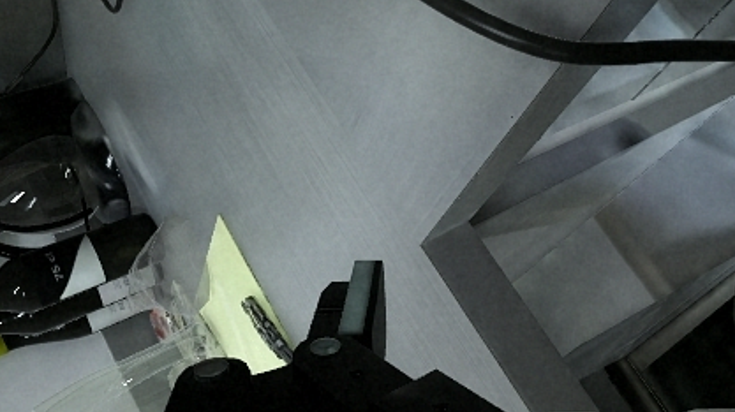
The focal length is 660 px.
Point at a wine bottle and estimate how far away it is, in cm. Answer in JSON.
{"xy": [103, 264], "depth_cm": 85.6}
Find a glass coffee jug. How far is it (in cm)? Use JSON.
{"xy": [48, 194], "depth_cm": 92.4}
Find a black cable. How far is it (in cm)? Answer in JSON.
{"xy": [624, 50], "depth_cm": 23.6}
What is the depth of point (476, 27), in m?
0.238
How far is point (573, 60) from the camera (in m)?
0.235
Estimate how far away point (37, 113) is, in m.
0.947
